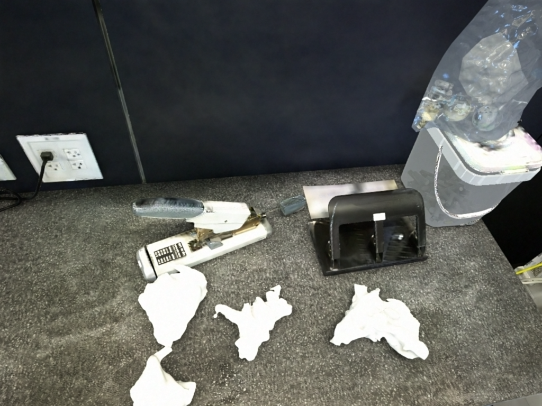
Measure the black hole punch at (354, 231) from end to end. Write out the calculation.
Actual size ≈ 26.8 cm
Opposite edges: (311, 239), (425, 220)
Size in pixels = sqrt((425 - 311)^2 + (239 - 220)^2) = 116 px
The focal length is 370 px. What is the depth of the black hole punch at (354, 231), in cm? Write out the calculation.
Distance from the camera = focal length * actual size / size in pixels = 370 * 26.8 / 116 = 85.5 cm
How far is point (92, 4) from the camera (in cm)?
62.0
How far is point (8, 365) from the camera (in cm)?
69.1
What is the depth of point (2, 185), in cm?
89.6
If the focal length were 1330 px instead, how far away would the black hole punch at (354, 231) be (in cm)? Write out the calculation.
Distance from the camera = focal length * actual size / size in pixels = 1330 * 26.8 / 116 = 307.3 cm
